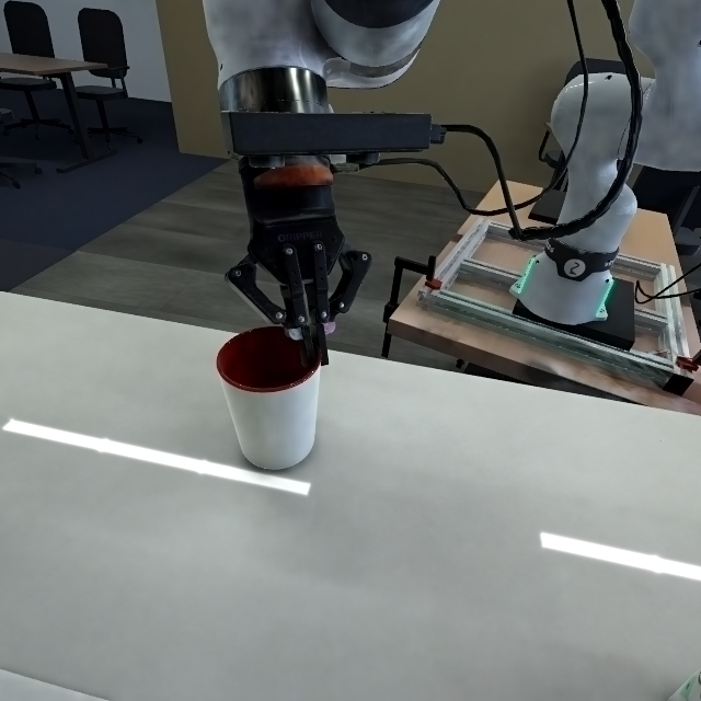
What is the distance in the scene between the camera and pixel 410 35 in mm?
304

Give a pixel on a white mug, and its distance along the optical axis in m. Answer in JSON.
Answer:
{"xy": [255, 356], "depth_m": 0.410}

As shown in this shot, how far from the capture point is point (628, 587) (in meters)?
0.346

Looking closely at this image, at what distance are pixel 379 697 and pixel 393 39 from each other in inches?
17.55

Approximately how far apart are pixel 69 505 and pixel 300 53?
41.1 centimetres

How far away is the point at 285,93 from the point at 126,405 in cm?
34.8

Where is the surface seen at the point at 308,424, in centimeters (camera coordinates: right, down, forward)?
(-3.8, 6.7, 38.7)

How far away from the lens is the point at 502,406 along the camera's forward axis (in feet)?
1.650

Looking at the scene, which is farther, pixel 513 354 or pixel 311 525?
pixel 513 354

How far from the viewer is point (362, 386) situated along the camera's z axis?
513 millimetres

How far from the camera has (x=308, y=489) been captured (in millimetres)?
396

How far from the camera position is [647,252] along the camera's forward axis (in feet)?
4.088

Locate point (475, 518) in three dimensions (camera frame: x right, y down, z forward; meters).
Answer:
(0.113, 0.152, 0.385)

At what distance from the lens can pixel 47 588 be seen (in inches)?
12.36

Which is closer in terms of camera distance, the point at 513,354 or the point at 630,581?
the point at 630,581

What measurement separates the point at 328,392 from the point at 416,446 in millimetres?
121

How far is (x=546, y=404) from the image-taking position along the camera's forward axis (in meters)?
0.511

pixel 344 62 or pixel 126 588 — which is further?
pixel 344 62
